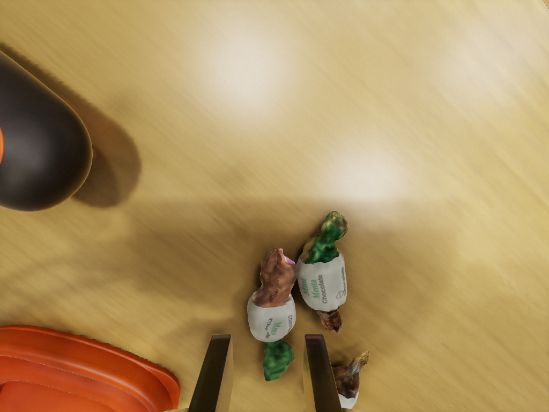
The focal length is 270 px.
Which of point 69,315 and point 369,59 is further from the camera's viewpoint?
point 69,315

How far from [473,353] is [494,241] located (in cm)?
6.1

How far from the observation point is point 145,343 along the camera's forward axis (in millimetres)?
135

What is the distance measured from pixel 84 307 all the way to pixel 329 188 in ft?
0.42

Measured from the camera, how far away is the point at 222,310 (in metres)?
0.13

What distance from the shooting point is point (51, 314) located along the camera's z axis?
0.429ft

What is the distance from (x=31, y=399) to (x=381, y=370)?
0.18 meters

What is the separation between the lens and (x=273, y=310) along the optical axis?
0.370ft

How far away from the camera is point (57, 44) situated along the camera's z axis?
0.10 metres

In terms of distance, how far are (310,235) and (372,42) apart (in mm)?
80

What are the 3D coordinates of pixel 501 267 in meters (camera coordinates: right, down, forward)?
(0.106, 0.029, 0.125)

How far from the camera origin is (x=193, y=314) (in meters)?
0.13

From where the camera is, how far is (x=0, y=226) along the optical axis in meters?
0.12

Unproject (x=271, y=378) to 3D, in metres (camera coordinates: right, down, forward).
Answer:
(-0.001, 0.079, 0.122)

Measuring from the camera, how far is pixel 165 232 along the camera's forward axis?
0.12 metres

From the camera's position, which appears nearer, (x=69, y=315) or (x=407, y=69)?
(x=407, y=69)

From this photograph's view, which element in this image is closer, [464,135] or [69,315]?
[464,135]
